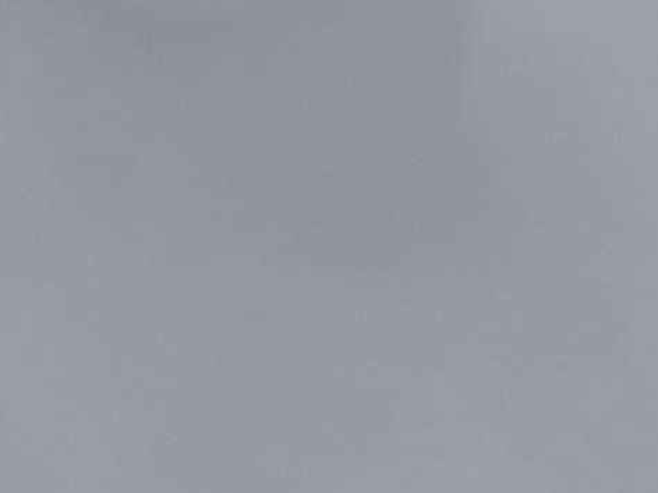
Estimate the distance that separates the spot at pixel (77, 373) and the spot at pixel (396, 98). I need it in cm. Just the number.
9.7
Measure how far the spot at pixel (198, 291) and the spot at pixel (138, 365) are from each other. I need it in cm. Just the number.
2.0
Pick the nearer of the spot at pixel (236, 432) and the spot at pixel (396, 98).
spot at pixel (236, 432)
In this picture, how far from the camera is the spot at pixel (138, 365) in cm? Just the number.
33.9
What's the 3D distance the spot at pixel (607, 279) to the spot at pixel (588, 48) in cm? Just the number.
6.5
